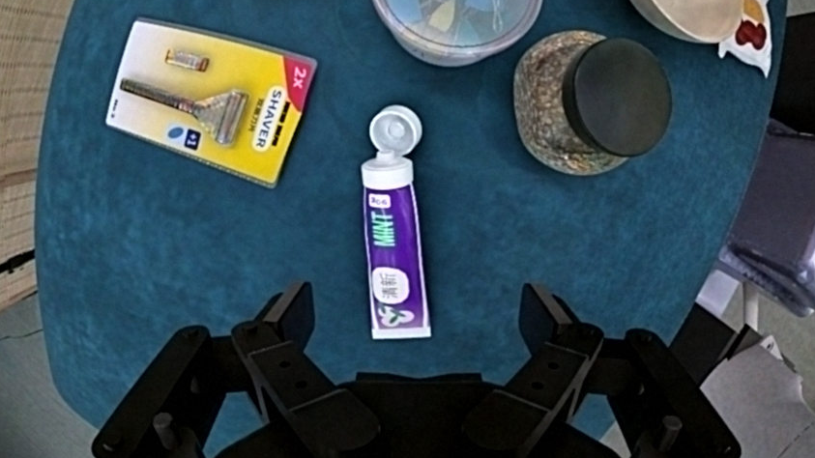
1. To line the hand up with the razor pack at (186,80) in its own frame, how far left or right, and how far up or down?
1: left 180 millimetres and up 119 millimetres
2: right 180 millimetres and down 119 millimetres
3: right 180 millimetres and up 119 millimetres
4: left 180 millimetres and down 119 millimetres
1
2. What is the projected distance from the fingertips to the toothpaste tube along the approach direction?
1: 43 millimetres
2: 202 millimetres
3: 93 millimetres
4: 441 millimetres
3
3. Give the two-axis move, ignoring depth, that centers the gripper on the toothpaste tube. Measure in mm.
Left 9 millimetres and up 5 millimetres.
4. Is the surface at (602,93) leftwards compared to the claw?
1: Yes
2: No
2
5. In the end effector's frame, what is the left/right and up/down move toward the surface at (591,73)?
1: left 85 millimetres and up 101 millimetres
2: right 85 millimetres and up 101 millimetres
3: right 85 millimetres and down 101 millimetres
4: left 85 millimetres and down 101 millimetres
2
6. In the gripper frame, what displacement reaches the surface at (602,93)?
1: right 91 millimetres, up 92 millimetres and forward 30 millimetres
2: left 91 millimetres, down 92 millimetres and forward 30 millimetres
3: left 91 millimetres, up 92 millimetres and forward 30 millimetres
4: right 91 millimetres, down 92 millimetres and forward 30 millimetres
1
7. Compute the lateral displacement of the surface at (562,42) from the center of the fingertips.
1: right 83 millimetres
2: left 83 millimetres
1
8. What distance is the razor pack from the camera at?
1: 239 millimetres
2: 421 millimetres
1
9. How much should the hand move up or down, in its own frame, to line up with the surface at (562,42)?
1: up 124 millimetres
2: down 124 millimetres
1
